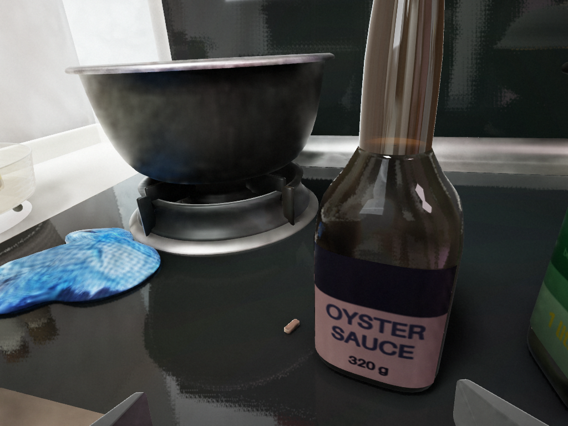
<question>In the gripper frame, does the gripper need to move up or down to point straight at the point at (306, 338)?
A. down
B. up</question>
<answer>A</answer>
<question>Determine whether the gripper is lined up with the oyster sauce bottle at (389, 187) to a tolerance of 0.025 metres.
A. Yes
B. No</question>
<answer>B</answer>
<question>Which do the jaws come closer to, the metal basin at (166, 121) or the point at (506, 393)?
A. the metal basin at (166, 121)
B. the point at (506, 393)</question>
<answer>B</answer>
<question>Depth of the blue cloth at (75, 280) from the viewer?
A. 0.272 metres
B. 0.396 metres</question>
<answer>A</answer>
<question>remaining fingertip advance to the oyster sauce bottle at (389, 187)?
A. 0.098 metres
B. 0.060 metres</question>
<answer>B</answer>
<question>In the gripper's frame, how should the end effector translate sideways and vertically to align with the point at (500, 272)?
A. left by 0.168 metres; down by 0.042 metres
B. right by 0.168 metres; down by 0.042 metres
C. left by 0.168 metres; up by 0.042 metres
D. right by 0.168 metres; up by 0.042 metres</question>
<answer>B</answer>
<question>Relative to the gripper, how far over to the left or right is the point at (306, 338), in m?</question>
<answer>right by 0.009 metres</answer>
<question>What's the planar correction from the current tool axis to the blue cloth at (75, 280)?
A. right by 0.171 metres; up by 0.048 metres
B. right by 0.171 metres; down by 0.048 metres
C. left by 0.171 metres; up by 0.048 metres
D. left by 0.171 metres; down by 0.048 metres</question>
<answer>D</answer>
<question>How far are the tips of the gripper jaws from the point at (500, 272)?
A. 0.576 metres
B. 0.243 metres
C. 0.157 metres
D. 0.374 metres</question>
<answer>B</answer>
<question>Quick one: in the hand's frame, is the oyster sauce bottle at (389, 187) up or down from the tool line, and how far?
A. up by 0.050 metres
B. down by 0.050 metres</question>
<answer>A</answer>
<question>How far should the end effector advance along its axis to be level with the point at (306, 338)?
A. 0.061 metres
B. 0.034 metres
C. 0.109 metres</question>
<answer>C</answer>
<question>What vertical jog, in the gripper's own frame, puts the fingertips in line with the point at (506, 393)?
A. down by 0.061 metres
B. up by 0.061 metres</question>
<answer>A</answer>
